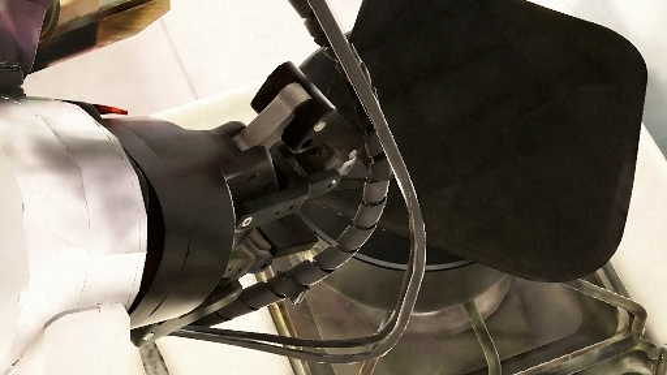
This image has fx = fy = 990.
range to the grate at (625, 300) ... 23.9 inches
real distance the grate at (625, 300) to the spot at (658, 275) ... 2.4 inches
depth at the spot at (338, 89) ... 22.7 inches
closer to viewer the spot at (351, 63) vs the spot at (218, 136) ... the spot at (351, 63)
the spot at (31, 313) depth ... 10.4 inches
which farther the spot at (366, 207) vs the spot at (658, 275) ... the spot at (658, 275)
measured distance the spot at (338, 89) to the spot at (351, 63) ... 10.4 inches
